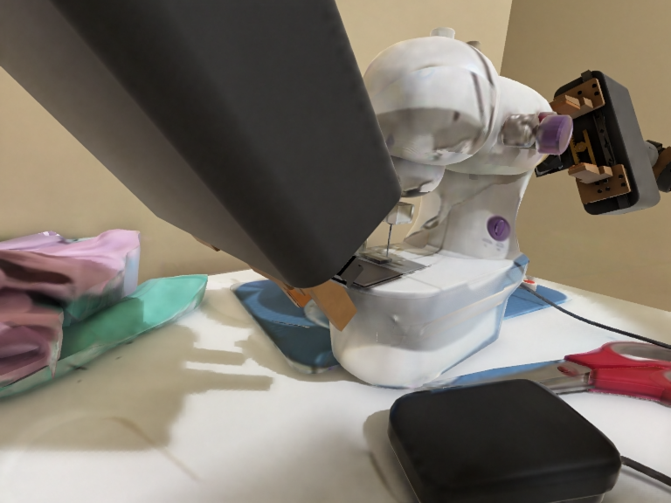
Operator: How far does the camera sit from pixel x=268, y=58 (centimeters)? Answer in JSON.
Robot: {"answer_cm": 6.1}
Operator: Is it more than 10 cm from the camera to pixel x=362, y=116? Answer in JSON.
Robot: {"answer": false}
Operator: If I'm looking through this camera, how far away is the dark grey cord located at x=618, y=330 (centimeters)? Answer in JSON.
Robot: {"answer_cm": 30.8}
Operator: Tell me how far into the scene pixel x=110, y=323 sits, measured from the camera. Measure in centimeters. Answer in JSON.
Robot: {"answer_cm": 24.5}
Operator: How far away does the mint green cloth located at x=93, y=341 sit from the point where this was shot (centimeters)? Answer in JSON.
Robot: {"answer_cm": 23.1}
